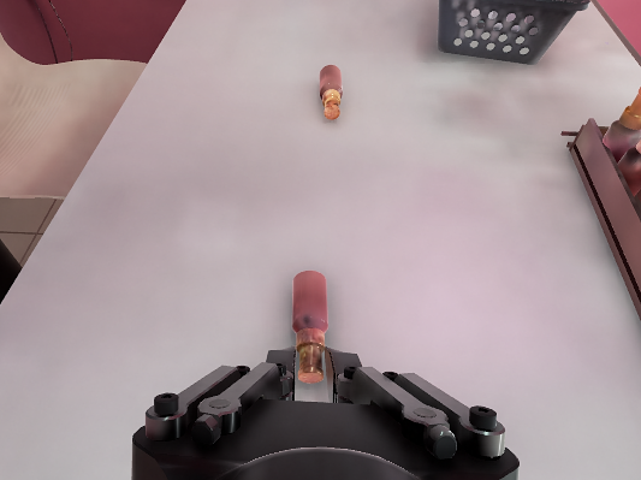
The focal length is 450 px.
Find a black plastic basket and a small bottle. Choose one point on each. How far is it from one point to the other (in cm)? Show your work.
Black plastic basket: pixel (450, 13), depth ≈ 39.2 cm
Small bottle: pixel (303, 285), depth ≈ 23.8 cm
Gap across the image ≈ 26.0 cm
Depth gap = 39.2 − 23.8 = 15.4 cm
Total distance = √(gap across the image² + depth gap²) = √(26.0² + 15.4²) = 30.2 cm
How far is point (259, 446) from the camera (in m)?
0.106
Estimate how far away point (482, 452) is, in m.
0.103
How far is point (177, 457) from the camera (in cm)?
10.0
